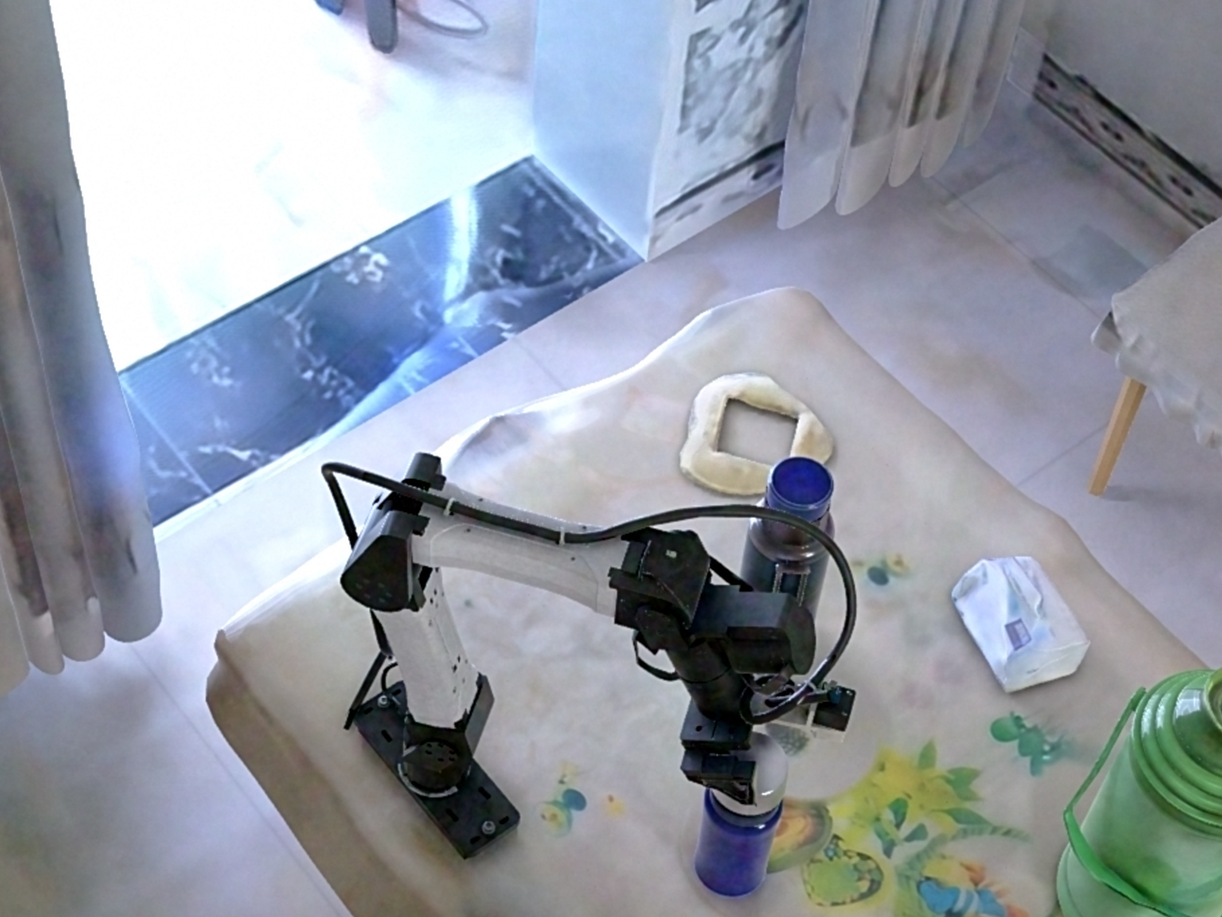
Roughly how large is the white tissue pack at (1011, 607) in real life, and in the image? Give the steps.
Real size ≈ 14.3 cm
Edge pixels: (982, 559), (1055, 678)
Size in the image = √((1055 - 982)² + (678 - 559)²) = 140 px
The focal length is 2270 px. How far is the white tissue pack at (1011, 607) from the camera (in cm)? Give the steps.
Depth = focal length · real size / size in the image = 2270 · 14.3 / 140 = 231.9 cm
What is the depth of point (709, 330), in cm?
265.2
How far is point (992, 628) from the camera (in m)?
2.358
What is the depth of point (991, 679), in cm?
236.3
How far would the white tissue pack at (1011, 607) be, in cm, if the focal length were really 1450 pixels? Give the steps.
Depth = focal length · real size / size in the image = 1450 · 14.3 / 140 = 148.1 cm
